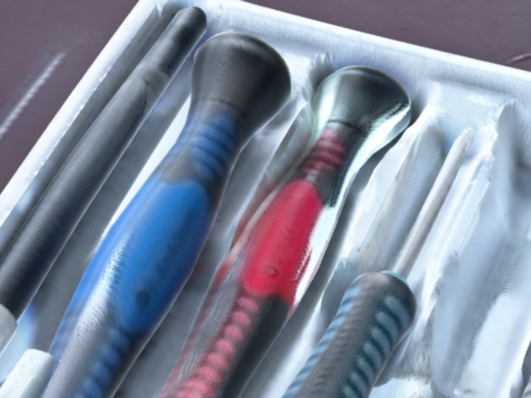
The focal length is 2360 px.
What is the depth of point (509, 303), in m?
0.41
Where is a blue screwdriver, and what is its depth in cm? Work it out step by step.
Location: (220, 111)
Endpoints: (95, 252), (178, 295)
Span in pixels = √((178 − 95)² + (295 − 252)²) = 93 px
Actual span ≈ 1.6 cm
Distance = focal length × actual span / span in pixels = 2360 × 1.6 / 93 = 40.6 cm
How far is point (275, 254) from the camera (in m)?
0.41
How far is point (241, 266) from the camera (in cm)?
40.6
